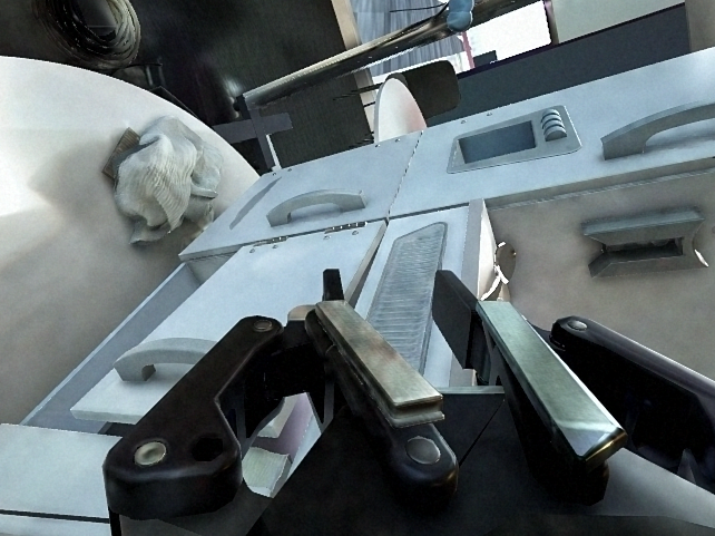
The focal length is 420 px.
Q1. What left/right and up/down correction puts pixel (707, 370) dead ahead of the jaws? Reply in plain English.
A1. 32.2 cm to the right and 15.4 cm down in the tool frame.

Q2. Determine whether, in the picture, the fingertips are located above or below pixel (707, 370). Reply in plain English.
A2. In the picture, the fingertips are above pixel (707, 370).

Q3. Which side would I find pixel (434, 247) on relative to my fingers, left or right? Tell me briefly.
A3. Right, I think.

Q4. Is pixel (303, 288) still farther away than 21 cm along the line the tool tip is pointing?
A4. No

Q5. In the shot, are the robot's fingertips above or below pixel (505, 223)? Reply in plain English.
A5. The robot's fingertips appear below pixel (505, 223) in the shot.

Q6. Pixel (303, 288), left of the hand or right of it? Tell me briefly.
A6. Looks like left.

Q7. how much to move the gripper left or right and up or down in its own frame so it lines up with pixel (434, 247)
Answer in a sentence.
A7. Aligning the claw with pixel (434, 247) in the gripper frame takes 6.8 cm to the right and 3.5 cm down.

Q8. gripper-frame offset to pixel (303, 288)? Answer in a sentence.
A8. In gripper coordinates, the offset from the fingertips to pixel (303, 288) is 3.6 cm to the left, 6.9 cm down and 15.3 cm forward.

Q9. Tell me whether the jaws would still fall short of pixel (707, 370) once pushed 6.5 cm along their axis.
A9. Yes

